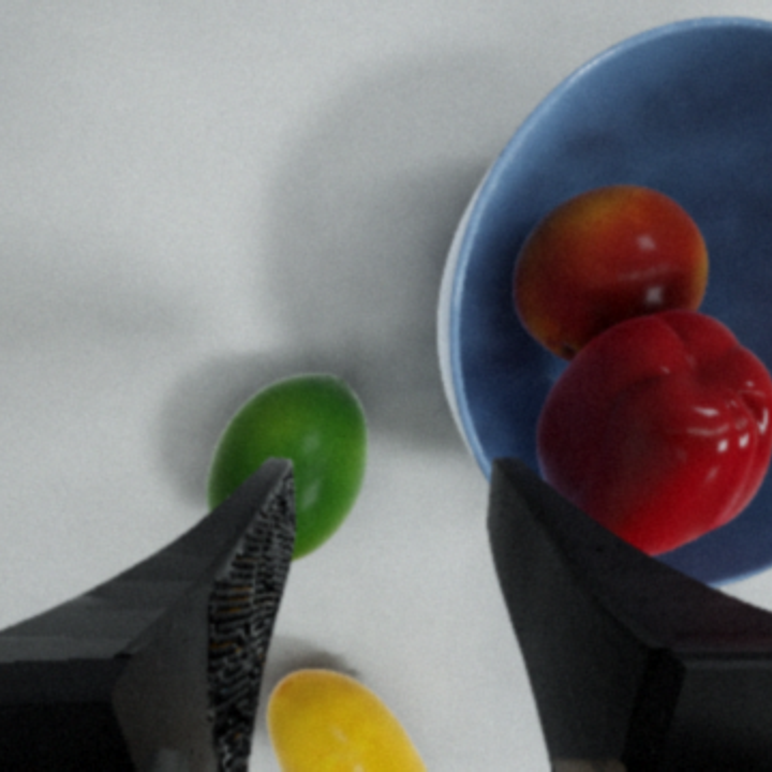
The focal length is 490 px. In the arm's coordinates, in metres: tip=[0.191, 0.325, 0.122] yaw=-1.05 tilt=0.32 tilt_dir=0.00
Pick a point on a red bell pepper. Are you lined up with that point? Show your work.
Red bell pepper: at (676, 421)
Spot straight below the gripper: (353, 417)
Gap right in the picture ≈ 0.084 m
Gap up in the picture ≈ 0.012 m
Picture right, in the arm's axes = (cos(yaw), sin(yaw)) = (cos(-1.05), sin(-1.05)) = (0.498, -0.867)
Picture up, in the arm's axes = (-sin(yaw), cos(yaw)) = (0.867, 0.498)
Move = gap right * picture right + gap up * picture up = 0.084 * (0.498, -0.867) + 0.012 * (0.867, 0.498) = (0.052, -0.067) m
Goal = tip + move = (0.191, 0.325) + (0.052, -0.067) = (0.243, 0.258) m
Length of the move = sqrt(0.052^2 + (-0.067)^2) = 0.085 m
Lined up (within 0.02 m)? 0.085 >= 0.02, so no
